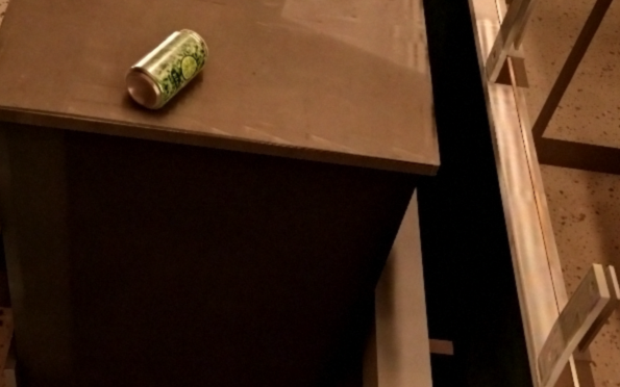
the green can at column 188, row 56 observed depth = 1.23 meters
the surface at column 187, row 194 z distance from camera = 1.31 meters
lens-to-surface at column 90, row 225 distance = 1.37 meters
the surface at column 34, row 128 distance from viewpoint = 1.21 meters
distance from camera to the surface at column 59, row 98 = 1.21 meters
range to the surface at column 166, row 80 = 1.19 meters
